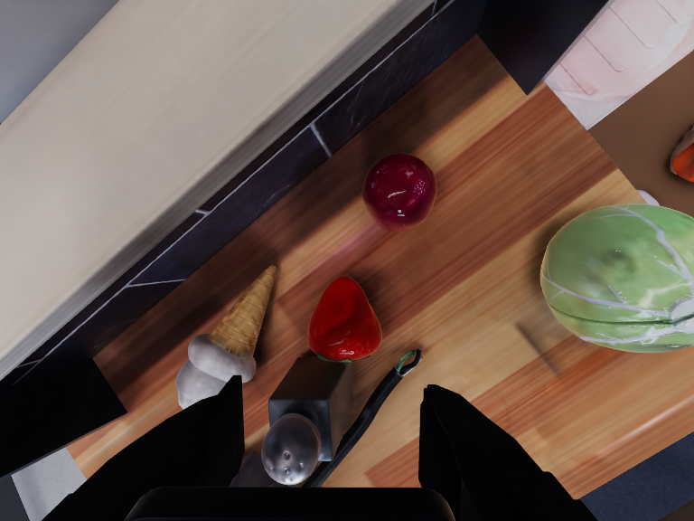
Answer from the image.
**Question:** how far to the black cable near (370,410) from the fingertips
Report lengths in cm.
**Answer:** approximately 9.1 cm

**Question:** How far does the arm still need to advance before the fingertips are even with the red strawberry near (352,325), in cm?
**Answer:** approximately 6.4 cm

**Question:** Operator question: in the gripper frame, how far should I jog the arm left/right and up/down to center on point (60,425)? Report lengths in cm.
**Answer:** 15.9 cm left, then 5.6 cm down

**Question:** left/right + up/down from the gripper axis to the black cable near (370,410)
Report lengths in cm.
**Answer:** 1.8 cm right, then 4.4 cm down

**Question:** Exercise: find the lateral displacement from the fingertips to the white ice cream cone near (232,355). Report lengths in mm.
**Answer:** 58 mm left

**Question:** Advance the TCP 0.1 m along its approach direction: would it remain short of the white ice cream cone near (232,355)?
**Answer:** nope

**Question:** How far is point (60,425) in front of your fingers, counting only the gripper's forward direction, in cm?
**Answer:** approximately 8.0 cm

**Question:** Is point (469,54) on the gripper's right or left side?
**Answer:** right

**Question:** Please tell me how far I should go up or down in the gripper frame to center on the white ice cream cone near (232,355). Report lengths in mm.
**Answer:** 12 mm down

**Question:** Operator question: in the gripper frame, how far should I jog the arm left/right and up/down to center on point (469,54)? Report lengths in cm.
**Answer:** 7.5 cm right, then 15.5 cm up

